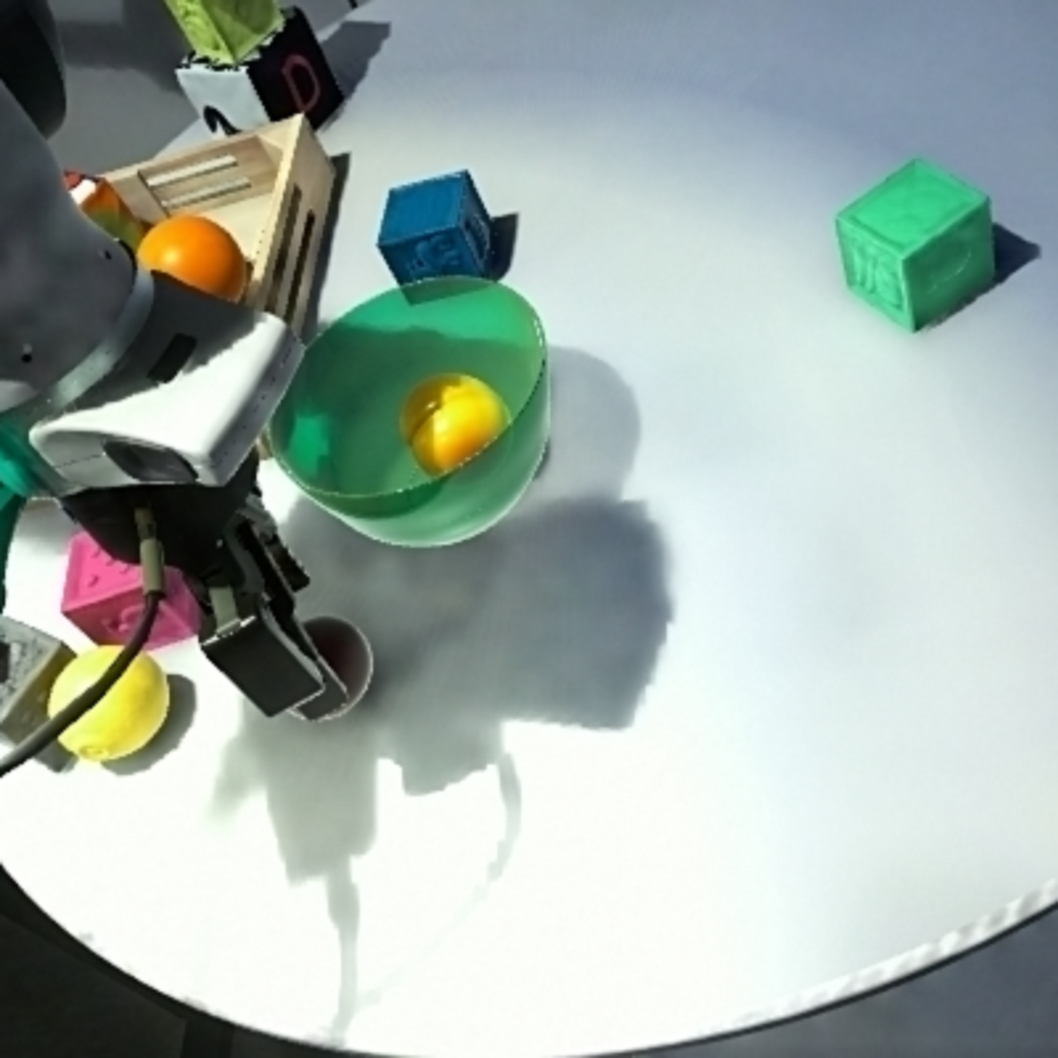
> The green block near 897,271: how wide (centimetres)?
The green block near 897,271: about 8.6 cm.
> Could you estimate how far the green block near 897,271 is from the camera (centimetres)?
Depth: 62.7 cm.
